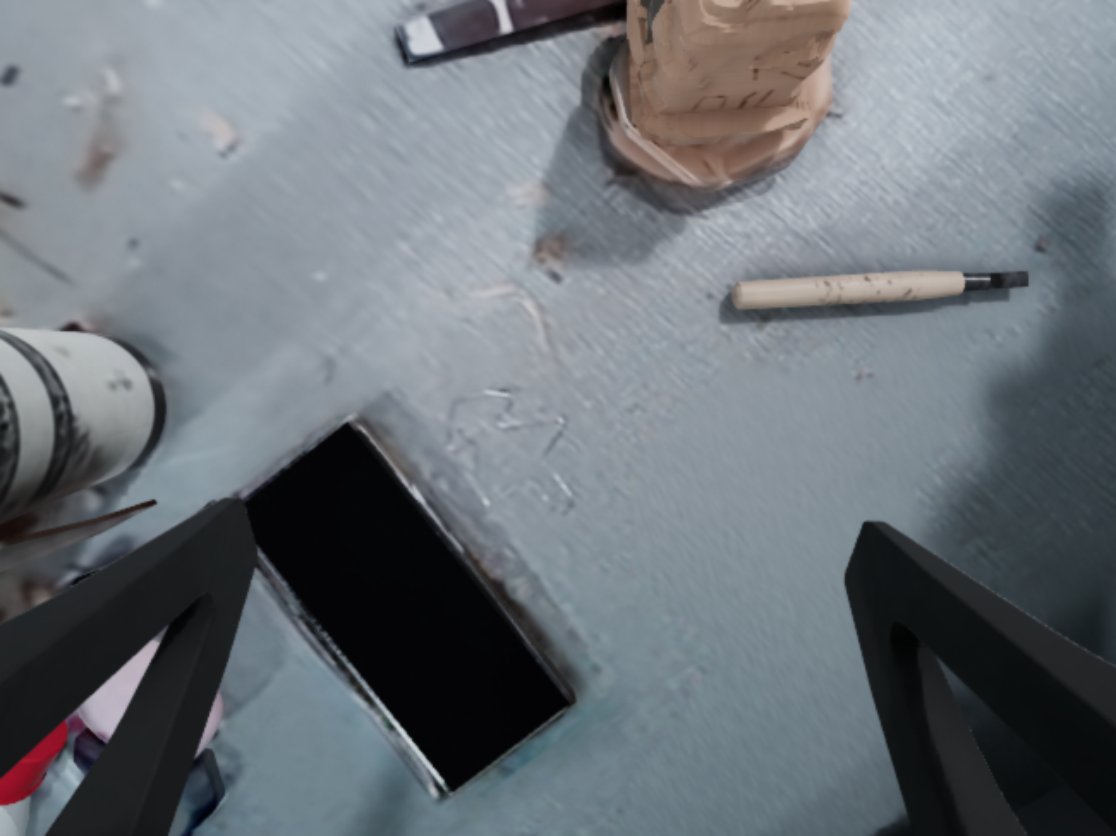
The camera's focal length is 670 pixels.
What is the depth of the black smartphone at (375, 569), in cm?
30.3
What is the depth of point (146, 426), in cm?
29.6
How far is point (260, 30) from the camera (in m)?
0.309
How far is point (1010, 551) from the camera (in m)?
0.307
